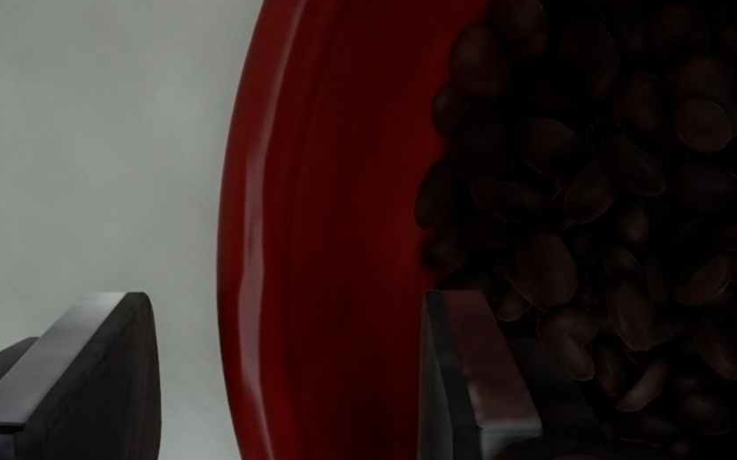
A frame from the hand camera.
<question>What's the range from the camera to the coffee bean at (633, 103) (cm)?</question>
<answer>10.4 cm, roughly.</answer>
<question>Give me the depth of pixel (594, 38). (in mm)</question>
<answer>Close to 105 mm.</answer>
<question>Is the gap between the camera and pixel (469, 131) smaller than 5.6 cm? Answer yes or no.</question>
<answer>no</answer>
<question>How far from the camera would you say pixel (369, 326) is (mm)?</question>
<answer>Somewhere near 111 mm.</answer>
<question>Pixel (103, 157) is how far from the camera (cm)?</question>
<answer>Looks like 17.0 cm.</answer>
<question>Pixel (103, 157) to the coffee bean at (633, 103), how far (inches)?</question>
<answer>Roughly 4.2 in.</answer>
